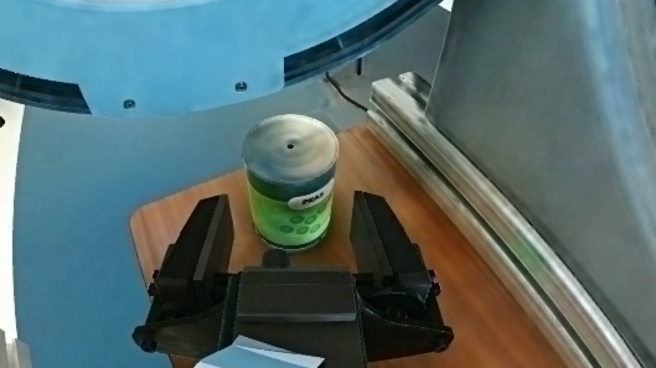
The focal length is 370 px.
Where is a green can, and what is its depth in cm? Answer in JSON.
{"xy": [295, 185], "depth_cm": 15.2}
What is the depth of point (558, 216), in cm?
13.9
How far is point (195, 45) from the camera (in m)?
0.102
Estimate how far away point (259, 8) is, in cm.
9.8
